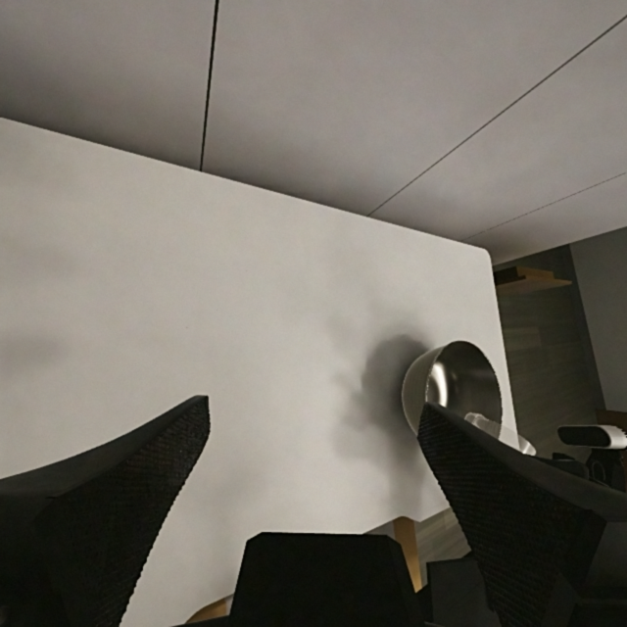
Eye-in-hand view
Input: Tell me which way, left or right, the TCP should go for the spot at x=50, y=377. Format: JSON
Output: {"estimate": "left"}
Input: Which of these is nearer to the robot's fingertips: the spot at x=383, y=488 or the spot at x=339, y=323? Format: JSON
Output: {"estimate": "spot at x=339, y=323"}
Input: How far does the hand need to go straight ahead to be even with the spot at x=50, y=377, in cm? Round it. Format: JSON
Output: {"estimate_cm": 14}
